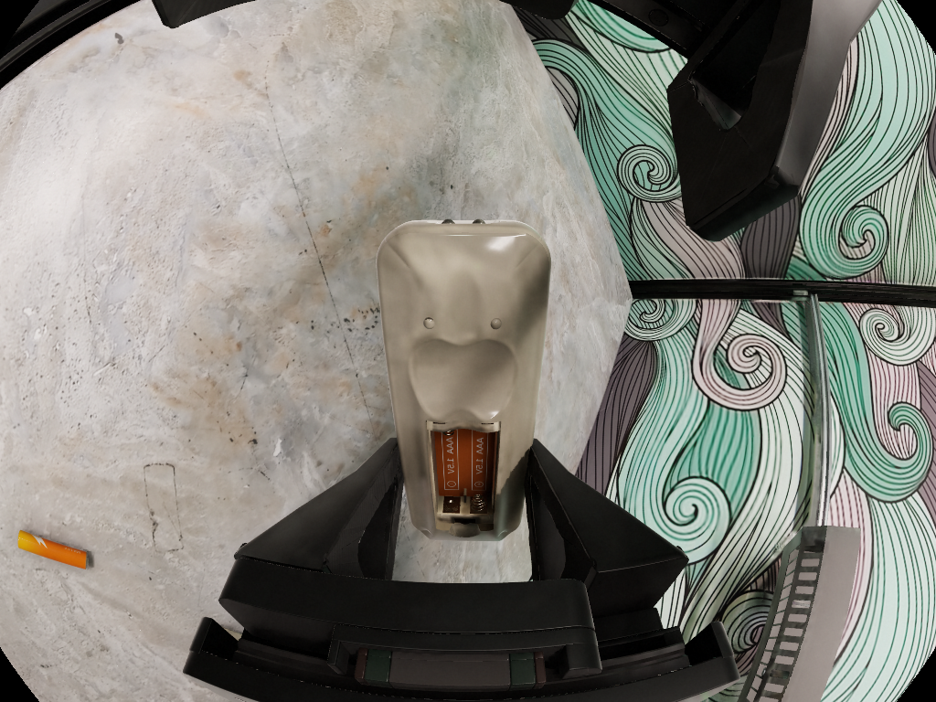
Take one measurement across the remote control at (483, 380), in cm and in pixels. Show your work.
Actual size ~ 4.7 cm
Edges: (388, 380), (540, 380)
Size in pixels = 540 - 388 = 152 px
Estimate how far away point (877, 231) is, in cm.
35.5
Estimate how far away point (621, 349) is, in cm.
69.4
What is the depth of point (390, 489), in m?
0.13
